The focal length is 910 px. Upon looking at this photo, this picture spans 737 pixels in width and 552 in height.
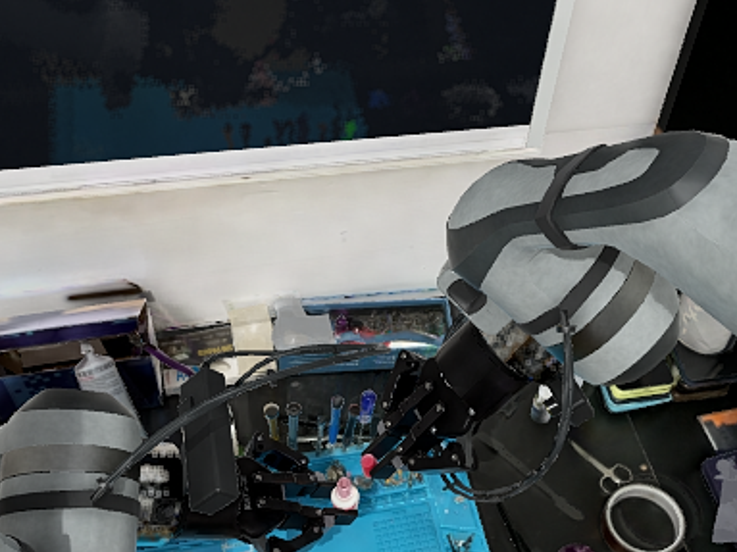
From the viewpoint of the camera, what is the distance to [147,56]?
856 millimetres

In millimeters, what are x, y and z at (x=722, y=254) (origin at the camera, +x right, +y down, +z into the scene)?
(168, -10, 422)

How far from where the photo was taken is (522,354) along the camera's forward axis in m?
0.720

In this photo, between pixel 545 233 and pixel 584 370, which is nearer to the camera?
pixel 545 233

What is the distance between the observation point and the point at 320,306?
113.1cm

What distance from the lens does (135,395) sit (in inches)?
41.05

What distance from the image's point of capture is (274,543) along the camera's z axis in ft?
2.609

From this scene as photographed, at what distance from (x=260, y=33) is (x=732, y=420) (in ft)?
2.299

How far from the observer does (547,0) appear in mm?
887

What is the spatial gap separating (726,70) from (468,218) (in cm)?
49.7

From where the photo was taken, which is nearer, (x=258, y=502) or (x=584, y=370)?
(x=584, y=370)

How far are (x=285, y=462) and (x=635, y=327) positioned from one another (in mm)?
409

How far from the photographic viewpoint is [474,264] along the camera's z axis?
1.991 ft

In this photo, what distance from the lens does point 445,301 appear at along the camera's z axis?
1.144m

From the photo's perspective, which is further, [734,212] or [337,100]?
[337,100]

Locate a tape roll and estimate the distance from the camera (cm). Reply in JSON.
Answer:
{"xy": [628, 491], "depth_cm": 98.4}

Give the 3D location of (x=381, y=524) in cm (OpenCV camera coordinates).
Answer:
(1.5, 26.9, 97.0)

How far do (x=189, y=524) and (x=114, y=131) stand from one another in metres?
0.388
